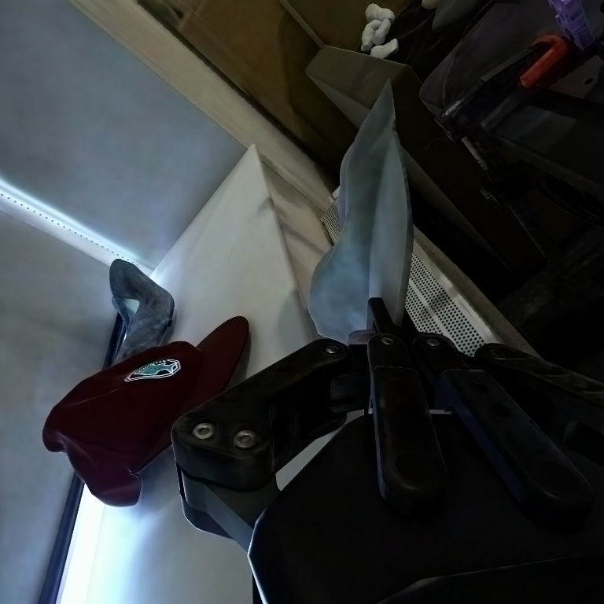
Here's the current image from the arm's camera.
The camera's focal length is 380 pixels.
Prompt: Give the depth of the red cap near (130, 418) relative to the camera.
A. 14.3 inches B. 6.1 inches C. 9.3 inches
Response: A

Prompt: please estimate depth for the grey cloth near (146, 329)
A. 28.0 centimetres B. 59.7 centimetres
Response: B

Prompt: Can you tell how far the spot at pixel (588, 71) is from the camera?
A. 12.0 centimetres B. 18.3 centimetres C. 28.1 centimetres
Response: C

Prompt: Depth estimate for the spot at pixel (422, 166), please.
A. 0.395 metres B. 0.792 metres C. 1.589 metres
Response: B

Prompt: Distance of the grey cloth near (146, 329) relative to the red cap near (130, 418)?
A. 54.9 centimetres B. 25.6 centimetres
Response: B

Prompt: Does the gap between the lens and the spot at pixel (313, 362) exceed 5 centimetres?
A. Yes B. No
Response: A

